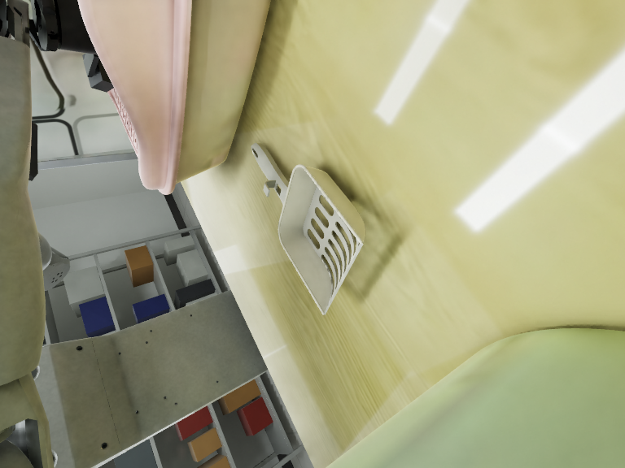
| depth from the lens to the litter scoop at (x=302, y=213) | 33.5 centimeters. |
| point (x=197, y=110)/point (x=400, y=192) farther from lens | Point (x=197, y=110). |
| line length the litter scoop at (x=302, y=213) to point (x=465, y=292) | 17.3 centimeters. |
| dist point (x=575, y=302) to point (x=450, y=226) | 7.5 centimeters. |
